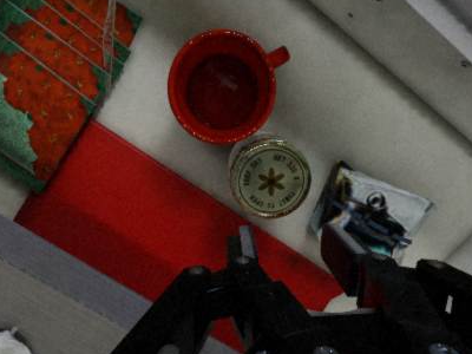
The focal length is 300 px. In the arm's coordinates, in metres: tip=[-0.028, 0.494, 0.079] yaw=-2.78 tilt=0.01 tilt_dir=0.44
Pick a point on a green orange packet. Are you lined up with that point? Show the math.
Green orange packet: pixel (61, 72)
Going straight down, the gripper lands at: (261, 187)
Gap right in the picture ≈ -0.200 m
Gap up in the picture ≈ 0.109 m
Picture right, in the arm's axes = (cos(yaw), sin(yaw)) = (cos(-2.78), sin(-2.78)) = (-0.935, -0.354)
Picture up, in the arm's axes = (-sin(yaw), cos(yaw)) = (0.354, -0.935)
Move = gap right × picture right + gap up × picture up = -0.200 × (-0.935, -0.354) + 0.109 × (0.354, -0.935) = (0.226, -0.031) m
Goal = tip + move = (-0.028, 0.494) + (0.226, -0.031) = (0.198, 0.463) m
Distance to move = √(0.226² + (-0.031)²) = 0.228 m
Lined up (within 0.02 m)? 0.228 ≥ 0.02, so no
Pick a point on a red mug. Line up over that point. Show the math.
Red mug: pixel (205, 91)
Going straight down, the gripper lands at: (261, 187)
Gap right in the picture ≈ -0.052 m
Gap up in the picture ≈ 0.086 m
Picture right, in the arm's axes = (cos(yaw), sin(yaw)) = (cos(-2.78), sin(-2.78)) = (-0.935, -0.354)
Picture up, in the arm's axes = (-sin(yaw), cos(yaw)) = (0.354, -0.935)
Move = gap right × picture right + gap up × picture up = -0.052 × (-0.935, -0.354) + 0.086 × (0.354, -0.935) = (0.079, -0.062) m
Goal = tip + move = (-0.028, 0.494) + (0.079, -0.062) = (0.051, 0.432) m
Distance to move = √(0.079² + (-0.062)²) = 0.100 m
Lined up before moving (within 0.02 m)? 0.100 ≥ 0.02, so no
